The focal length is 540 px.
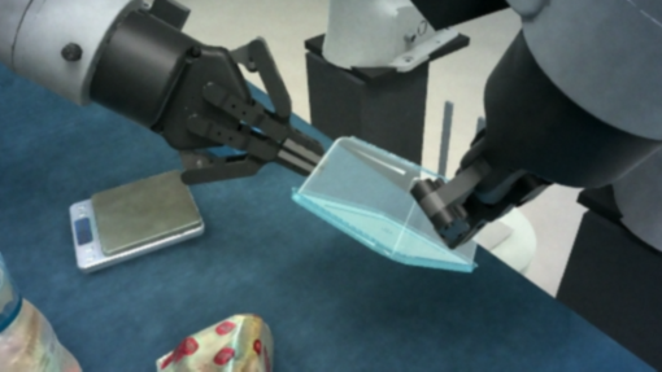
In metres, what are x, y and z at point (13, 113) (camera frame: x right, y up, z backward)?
(-0.445, 0.102, -0.759)

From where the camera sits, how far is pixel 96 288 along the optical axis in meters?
0.502

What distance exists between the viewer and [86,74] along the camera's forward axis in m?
0.352

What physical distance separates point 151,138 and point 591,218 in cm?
52.4

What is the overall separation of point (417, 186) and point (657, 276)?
0.379 metres

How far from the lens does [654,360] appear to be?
0.558 meters

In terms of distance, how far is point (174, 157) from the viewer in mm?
659

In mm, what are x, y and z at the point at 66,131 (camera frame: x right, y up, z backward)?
(-349, 72, -716)

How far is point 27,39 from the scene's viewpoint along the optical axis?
341 millimetres

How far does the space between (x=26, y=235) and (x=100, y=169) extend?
11.8 cm

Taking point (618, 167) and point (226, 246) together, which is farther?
point (226, 246)

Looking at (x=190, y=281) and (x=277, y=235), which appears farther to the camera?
(x=277, y=235)

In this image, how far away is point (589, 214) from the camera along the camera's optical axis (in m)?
0.552

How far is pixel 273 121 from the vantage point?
402mm

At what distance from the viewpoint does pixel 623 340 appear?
1.904 feet

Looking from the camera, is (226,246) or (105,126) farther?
(105,126)

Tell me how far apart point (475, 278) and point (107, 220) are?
364 millimetres
